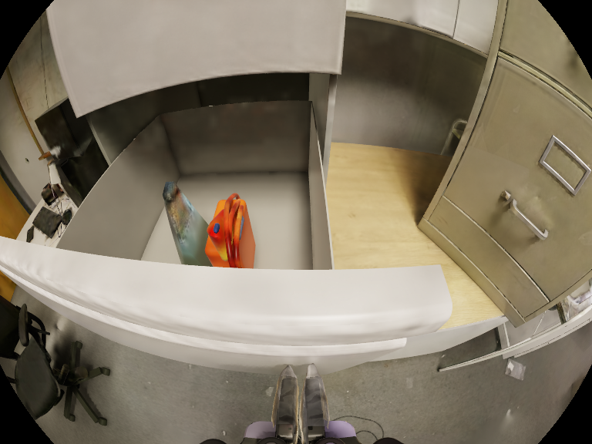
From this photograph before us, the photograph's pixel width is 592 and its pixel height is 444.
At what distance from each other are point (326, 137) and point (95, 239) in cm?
38.3

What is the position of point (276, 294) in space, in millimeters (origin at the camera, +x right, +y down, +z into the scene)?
(-5, 18, 55)

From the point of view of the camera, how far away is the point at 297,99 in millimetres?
646

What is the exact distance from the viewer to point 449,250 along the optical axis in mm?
446

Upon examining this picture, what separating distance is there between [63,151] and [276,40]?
80.4cm

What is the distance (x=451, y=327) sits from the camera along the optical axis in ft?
1.148

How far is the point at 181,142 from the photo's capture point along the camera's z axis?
1.574 feet

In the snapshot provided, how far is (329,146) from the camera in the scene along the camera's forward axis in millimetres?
291

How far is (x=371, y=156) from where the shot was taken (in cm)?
71.5

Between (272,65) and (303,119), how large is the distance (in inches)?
10.46

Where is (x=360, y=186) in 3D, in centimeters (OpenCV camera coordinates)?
(18.1, -10.1, 61.3)

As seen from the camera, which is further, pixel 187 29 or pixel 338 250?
pixel 338 250

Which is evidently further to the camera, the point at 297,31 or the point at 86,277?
the point at 297,31

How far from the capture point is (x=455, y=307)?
37.3 centimetres

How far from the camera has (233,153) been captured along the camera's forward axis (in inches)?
20.17

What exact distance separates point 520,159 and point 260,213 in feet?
1.667

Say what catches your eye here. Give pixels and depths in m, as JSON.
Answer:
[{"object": "office chair", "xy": [98, 371], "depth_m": 0.792}, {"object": "clear bag", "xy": [509, 364], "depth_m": 0.847}]

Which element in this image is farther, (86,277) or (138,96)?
(138,96)
